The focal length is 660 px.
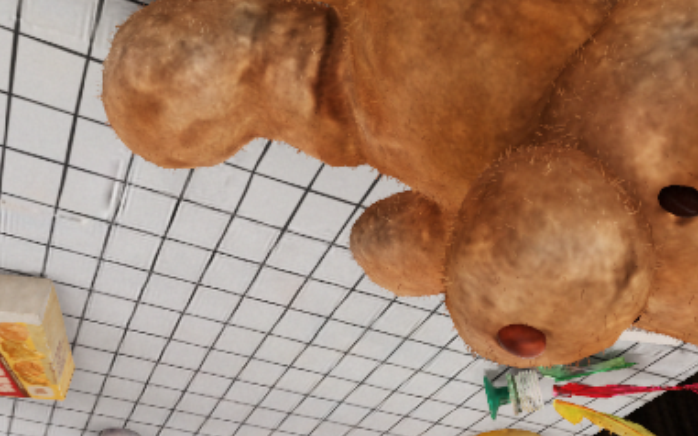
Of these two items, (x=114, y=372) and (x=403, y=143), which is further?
(x=114, y=372)

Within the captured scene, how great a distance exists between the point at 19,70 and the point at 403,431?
0.556 meters

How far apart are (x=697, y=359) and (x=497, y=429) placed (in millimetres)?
228

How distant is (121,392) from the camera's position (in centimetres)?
69.3

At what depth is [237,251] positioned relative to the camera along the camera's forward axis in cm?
51.1

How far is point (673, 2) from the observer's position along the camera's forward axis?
19.0cm

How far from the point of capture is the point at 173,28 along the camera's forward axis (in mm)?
296

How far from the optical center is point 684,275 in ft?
0.651

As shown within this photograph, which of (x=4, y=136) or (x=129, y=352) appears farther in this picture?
(x=129, y=352)

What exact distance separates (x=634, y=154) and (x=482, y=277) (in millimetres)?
55

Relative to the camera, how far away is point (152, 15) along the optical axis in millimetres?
304

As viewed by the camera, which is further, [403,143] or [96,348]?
[96,348]

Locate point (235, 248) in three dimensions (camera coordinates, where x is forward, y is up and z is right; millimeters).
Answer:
(507, -23, -86)

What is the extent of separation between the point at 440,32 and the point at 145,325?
17.86 inches

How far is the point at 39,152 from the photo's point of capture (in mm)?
434

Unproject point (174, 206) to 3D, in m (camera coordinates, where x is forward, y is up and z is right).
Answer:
(0.471, 0.009, -0.123)

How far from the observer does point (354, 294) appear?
552mm

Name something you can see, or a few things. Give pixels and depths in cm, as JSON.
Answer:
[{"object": "teddy bear", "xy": [554, 61], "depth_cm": 20.8}]
